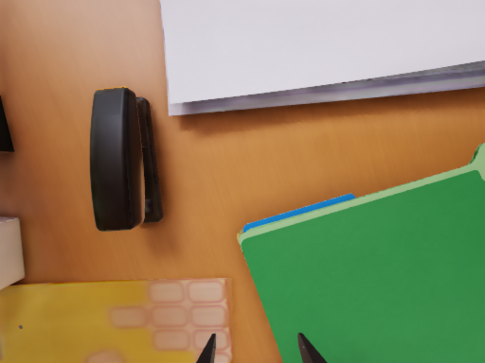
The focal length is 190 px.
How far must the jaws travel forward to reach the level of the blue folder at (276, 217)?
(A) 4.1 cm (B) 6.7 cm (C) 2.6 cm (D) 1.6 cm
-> B
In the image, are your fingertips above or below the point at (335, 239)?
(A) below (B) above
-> A
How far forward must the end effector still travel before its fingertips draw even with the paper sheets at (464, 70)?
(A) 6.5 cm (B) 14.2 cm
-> A
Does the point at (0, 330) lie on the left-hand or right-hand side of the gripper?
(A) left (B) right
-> A
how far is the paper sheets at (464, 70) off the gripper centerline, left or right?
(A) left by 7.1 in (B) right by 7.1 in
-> B
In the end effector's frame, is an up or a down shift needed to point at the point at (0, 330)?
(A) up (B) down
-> B
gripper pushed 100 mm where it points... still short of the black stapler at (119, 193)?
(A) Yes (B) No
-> B
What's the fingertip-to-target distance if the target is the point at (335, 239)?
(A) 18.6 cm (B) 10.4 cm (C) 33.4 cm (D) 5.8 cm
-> B
